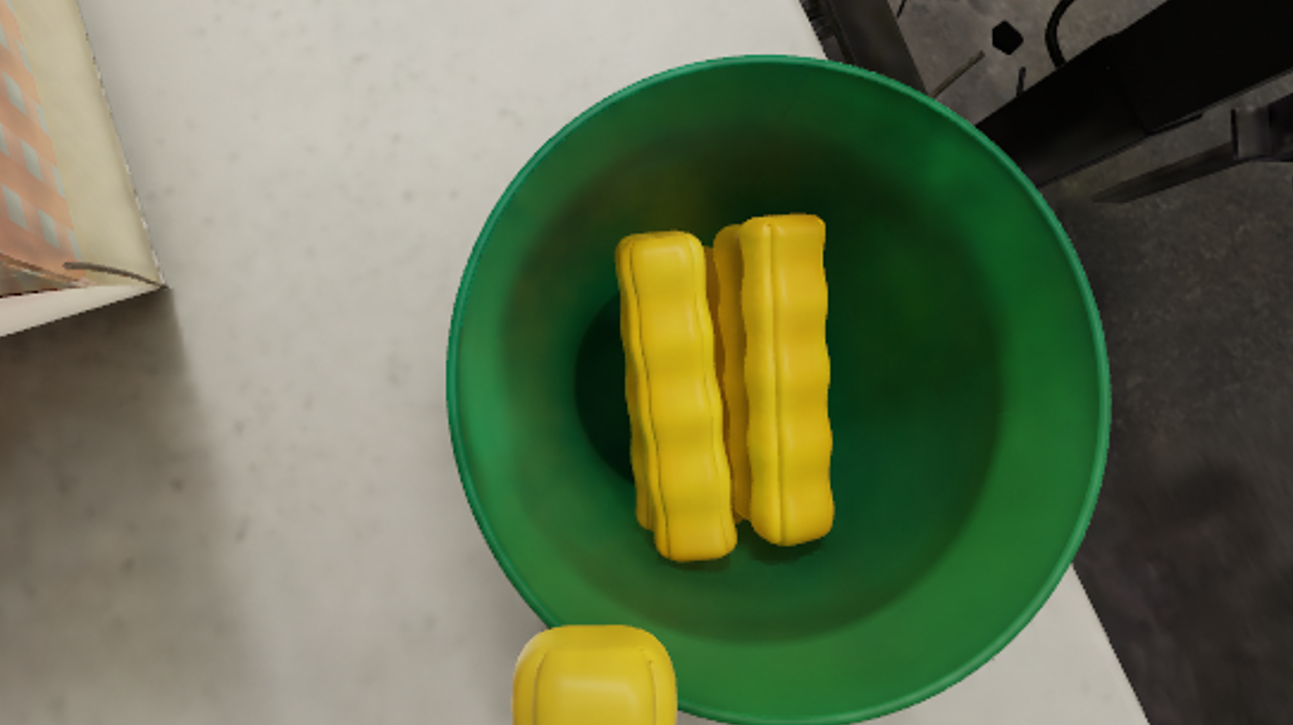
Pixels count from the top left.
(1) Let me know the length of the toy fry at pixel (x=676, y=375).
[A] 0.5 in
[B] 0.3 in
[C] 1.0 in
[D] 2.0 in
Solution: [D]
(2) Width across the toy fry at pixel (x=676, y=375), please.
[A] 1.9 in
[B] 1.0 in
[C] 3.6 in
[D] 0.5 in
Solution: [D]
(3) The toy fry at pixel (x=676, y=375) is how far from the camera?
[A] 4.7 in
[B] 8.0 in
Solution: [A]
